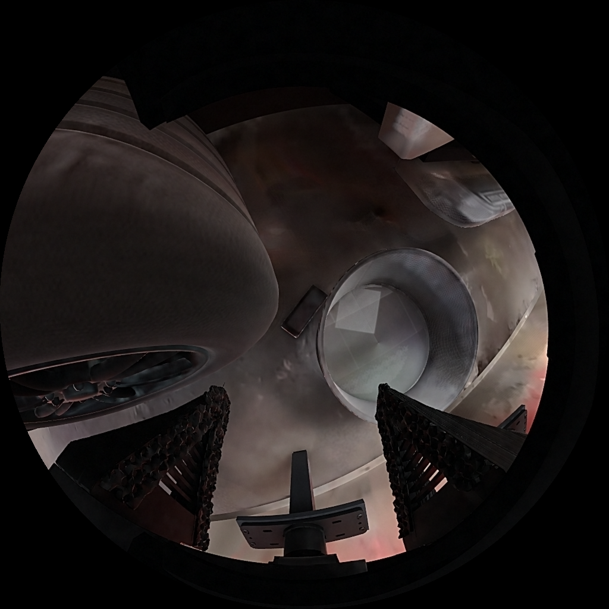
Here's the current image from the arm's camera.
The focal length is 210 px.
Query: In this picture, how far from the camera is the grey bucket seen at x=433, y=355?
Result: 40.6 cm
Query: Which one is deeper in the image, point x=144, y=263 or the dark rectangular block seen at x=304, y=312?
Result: the dark rectangular block seen at x=304, y=312
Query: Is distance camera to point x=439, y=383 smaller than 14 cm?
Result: no
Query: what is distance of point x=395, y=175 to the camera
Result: 76.7 cm
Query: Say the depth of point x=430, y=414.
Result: 5.4 cm
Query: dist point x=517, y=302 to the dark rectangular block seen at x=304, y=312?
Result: 103.5 cm
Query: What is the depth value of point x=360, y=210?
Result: 70.1 cm
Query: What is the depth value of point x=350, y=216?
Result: 69.3 cm
